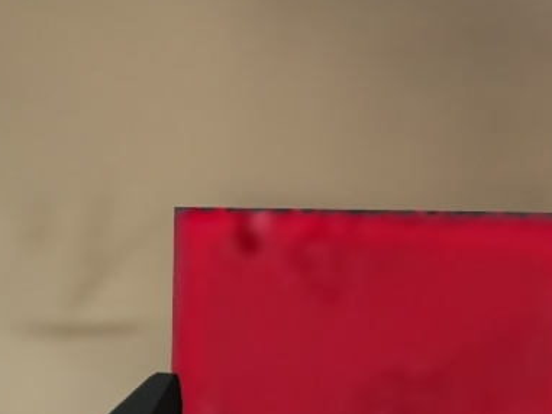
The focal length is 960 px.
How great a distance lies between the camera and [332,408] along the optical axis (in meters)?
0.115

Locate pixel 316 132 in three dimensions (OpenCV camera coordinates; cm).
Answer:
(0.7, -1.2, 15.4)

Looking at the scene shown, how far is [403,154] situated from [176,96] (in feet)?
0.122

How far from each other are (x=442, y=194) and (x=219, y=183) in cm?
3.6

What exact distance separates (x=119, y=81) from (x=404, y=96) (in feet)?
0.147

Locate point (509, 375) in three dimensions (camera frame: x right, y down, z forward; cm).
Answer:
(2.8, 2.0, 11.3)

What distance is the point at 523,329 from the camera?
0.372ft

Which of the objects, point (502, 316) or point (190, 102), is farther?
point (190, 102)

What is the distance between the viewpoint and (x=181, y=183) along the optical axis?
6.09 inches

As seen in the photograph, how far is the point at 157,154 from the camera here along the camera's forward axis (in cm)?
15.4

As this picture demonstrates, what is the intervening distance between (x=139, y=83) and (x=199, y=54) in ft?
0.034

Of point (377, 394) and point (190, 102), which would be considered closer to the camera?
point (377, 394)

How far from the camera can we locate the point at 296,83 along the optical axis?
0.501 feet

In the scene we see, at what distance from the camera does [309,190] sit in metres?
0.155

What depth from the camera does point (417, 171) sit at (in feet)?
0.508

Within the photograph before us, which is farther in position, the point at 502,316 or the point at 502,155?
the point at 502,155

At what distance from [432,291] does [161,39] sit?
63mm

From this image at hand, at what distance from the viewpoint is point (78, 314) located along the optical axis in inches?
6.21

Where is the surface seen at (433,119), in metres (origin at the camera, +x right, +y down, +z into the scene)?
(0.025, -0.014, 0.154)

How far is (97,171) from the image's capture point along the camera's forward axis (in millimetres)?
154
